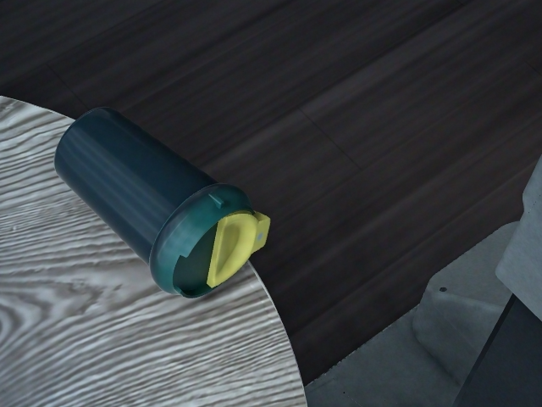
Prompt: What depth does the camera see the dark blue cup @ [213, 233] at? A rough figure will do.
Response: 3 feet

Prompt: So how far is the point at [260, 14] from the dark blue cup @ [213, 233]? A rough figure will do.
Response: 6 feet

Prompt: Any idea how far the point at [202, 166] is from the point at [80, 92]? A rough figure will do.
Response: 1 foot

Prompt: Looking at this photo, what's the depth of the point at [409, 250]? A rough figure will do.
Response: 7 feet

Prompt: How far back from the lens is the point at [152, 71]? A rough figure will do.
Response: 8 feet

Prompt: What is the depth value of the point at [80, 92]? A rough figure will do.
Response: 8 feet

